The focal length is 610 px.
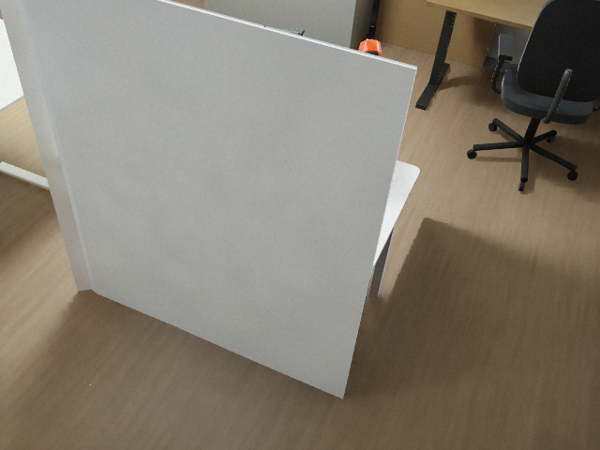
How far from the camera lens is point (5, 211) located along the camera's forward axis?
10.128 ft

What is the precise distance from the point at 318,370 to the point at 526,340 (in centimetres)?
99.2

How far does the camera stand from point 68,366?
2.469m

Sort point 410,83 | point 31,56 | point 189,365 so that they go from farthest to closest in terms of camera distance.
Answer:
point 189,365, point 31,56, point 410,83

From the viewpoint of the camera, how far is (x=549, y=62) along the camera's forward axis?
303.0 centimetres

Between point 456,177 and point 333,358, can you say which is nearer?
point 333,358

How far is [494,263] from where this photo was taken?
120.41 inches

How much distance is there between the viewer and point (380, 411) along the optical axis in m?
2.420

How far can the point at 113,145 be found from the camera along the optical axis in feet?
6.791

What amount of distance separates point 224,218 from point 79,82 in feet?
2.076

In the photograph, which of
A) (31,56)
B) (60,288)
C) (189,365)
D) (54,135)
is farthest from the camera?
(60,288)

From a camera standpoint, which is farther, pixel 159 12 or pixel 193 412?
pixel 193 412

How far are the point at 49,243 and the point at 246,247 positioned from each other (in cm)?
132.1

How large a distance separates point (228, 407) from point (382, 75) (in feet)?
4.843

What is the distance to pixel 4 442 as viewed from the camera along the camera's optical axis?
2223mm

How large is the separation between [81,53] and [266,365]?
1386mm

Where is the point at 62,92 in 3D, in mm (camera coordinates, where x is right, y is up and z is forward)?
(-780, 435, 2010)

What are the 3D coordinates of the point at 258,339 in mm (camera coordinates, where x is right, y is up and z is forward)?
(-166, -456, 2434)

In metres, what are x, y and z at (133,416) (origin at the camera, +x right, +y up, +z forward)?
(-0.633, -0.729, 2.330)

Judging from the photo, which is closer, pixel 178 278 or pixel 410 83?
pixel 410 83

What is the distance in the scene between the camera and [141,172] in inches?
82.69

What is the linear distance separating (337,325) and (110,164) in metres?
0.977

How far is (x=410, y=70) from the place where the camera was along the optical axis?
1460mm
